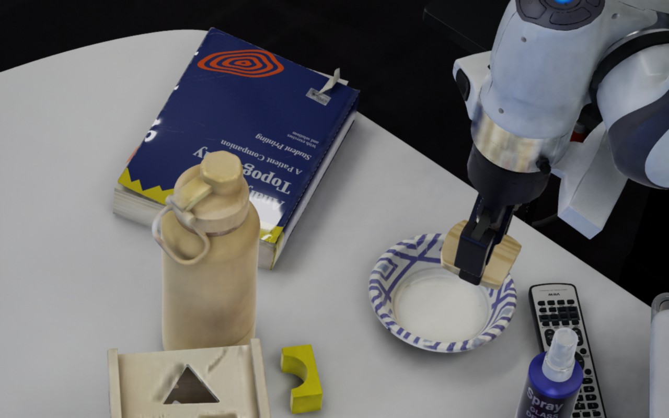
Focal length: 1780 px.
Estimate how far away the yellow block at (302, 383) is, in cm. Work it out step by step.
Physical size ≈ 6.6 cm
Endpoints: (293, 346), (309, 411)
Apparent size = √((309 - 293)² + (411 - 346)²) = 67 px
Depth = focal length × physical size / apparent size = 1780 × 6.6 / 67 = 175.3 cm
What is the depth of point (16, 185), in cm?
191.1
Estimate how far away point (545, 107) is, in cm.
148.7
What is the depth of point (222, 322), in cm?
169.7
